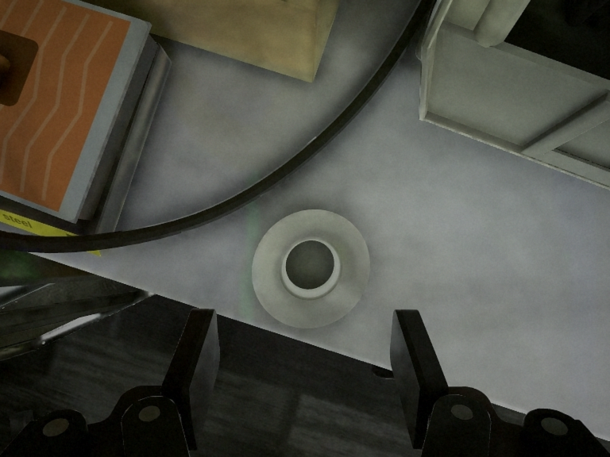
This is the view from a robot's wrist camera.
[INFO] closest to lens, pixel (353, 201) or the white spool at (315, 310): white spool at (315, 310)
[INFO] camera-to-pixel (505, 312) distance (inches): 8.3
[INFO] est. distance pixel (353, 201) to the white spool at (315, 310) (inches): 2.3
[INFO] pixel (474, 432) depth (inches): 4.1
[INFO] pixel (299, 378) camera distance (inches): 48.8
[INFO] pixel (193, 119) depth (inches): 8.5
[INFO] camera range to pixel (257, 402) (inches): 48.7
